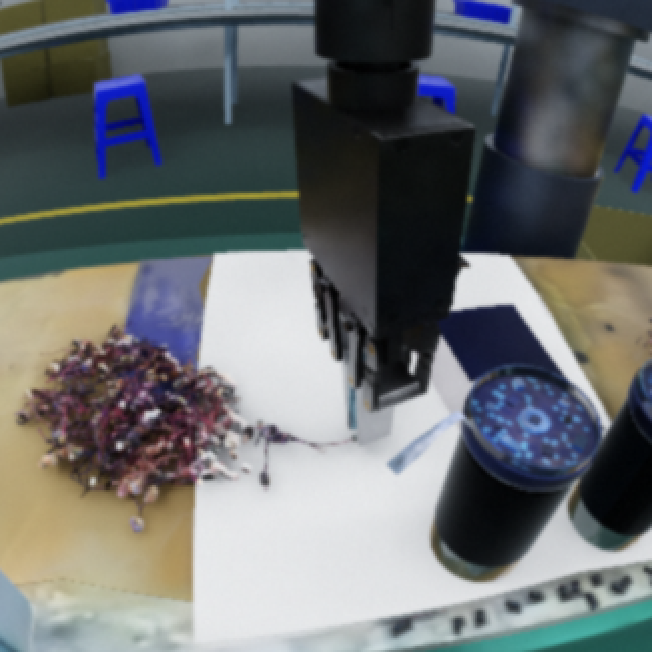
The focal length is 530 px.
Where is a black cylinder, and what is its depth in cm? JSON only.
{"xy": [498, 534], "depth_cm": 25.3}
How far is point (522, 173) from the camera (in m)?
0.558
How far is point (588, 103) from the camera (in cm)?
48.8
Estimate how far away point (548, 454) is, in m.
0.223
